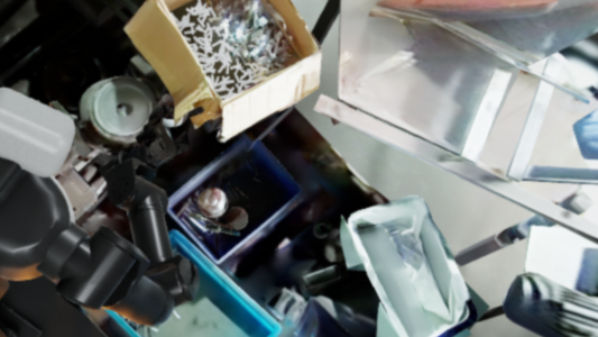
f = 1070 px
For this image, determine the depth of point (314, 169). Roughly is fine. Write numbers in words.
two hundred seventy-three centimetres
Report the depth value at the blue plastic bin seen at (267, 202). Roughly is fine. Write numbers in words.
two hundred sixty-seven centimetres
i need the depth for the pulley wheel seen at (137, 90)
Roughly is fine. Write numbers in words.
two hundred fifty-nine centimetres
